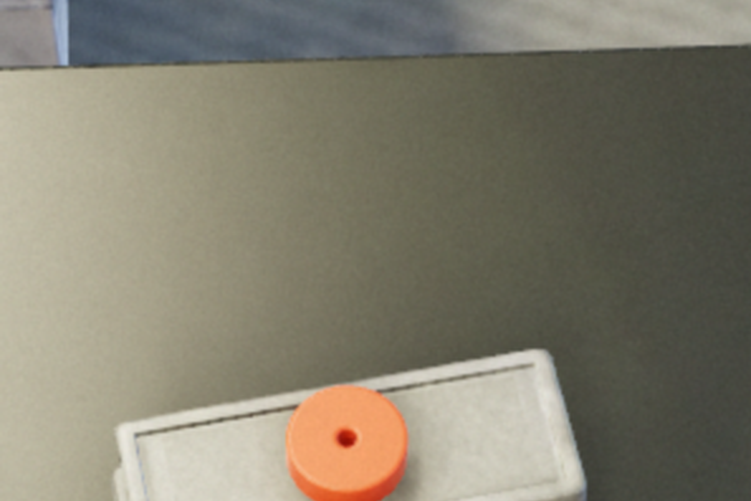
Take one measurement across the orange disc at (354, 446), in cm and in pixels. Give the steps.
True size ≈ 3.3 cm
Endpoints: (286, 446), (407, 446)
Size in pixels = 407 - 286 = 121 px
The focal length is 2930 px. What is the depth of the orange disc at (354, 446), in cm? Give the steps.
Depth = focal length × true size / size in pixels = 2930 × 3.3 / 121 = 79.9 cm
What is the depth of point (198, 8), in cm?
185.7
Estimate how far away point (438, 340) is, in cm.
91.2
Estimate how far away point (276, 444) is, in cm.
82.6
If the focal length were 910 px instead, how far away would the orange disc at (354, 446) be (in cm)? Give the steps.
Depth = focal length × true size / size in pixels = 910 × 3.3 / 121 = 24.8 cm
